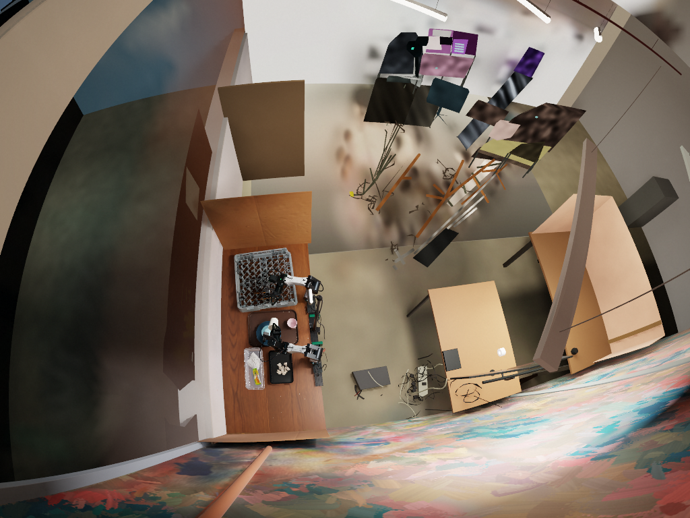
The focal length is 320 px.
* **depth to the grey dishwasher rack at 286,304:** 254 centimeters
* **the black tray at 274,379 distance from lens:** 232 centimeters
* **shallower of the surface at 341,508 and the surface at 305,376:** the surface at 341,508
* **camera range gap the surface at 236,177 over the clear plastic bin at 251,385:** 126 centimeters
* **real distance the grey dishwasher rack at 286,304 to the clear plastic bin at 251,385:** 72 centimeters
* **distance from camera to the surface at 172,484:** 77 centimeters
